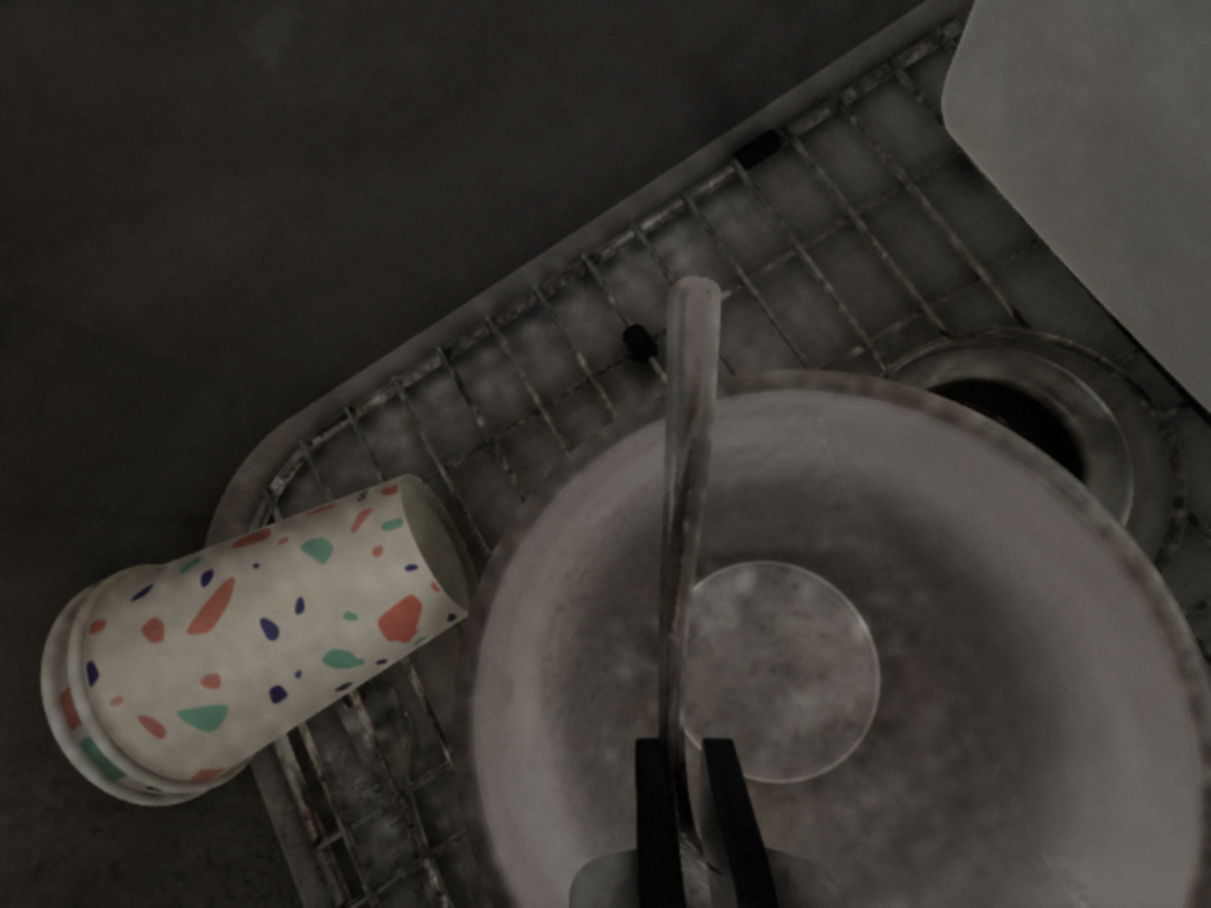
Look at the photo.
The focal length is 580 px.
Which of the white speckled cup at (182, 677) or the wire sink grid at (634, 342) is the shorter distance from the camera?
Options: the white speckled cup | the wire sink grid
the white speckled cup
I'm about to grab the white speckled cup at (182, 677). How wide is it?
Options: 4.1cm | 12.2cm | 21.0cm | 7.1cm
7.1cm
What distance separates the utensil at (683, 369) from the camera?
Options: 11.9cm | 6.1cm
11.9cm
